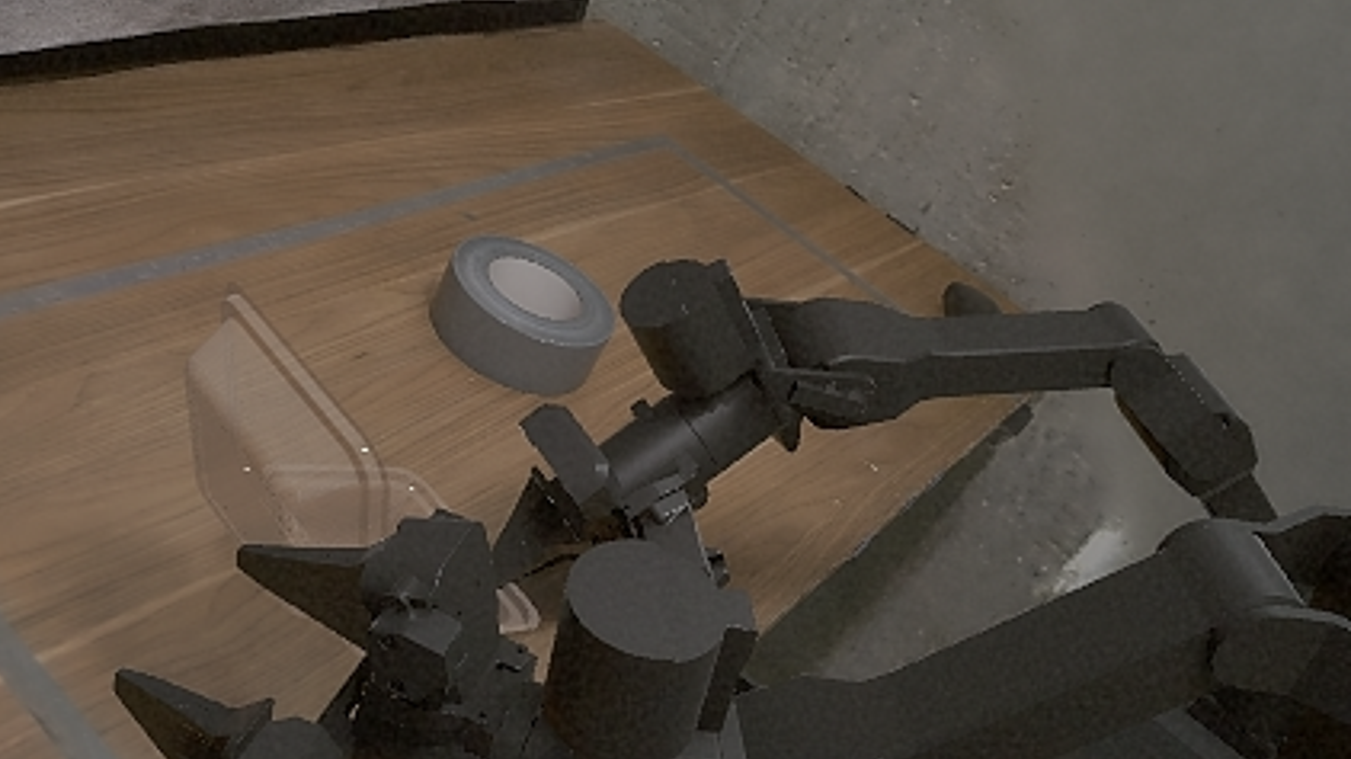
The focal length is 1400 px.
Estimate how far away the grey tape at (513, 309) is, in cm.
108.2
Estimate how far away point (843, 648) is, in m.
1.867
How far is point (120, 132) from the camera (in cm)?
113.4
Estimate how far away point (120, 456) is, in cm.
83.5
